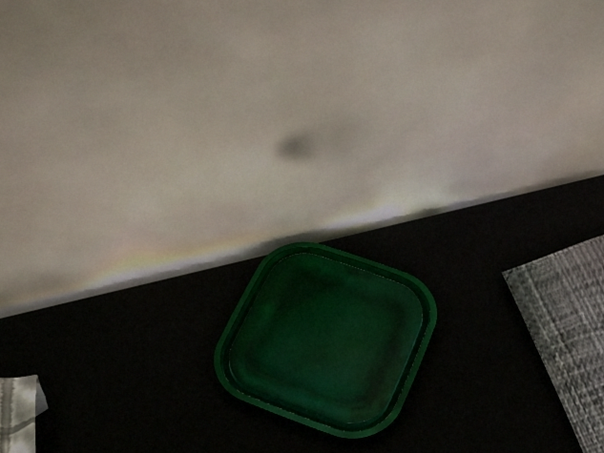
estimated depth of the spot at (218, 342) = 41.1cm
distance from camera to the spot at (297, 321) = 41.8cm
the spot at (555, 300) observed depth = 41.4cm
